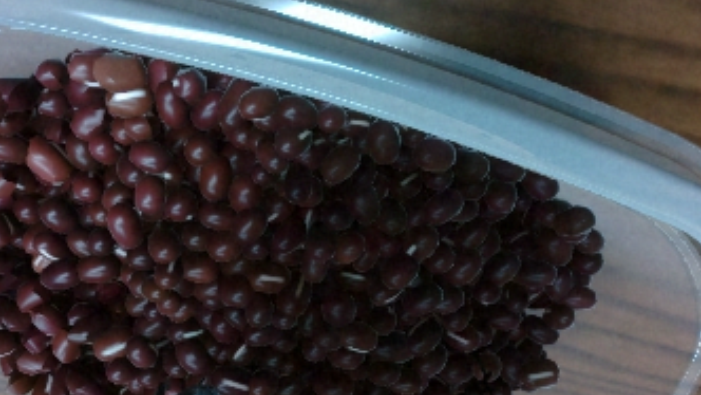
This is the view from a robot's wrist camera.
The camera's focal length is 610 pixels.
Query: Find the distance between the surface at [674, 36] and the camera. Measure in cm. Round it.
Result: Approximately 15 cm.
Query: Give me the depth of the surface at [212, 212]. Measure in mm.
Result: Approximately 118 mm.
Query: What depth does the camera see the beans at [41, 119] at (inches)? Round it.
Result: Approximately 5 in.
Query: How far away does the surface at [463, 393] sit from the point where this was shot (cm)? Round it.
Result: Approximately 8 cm.
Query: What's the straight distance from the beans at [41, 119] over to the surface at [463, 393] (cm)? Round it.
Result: Approximately 9 cm.
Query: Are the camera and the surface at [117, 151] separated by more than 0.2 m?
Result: No.
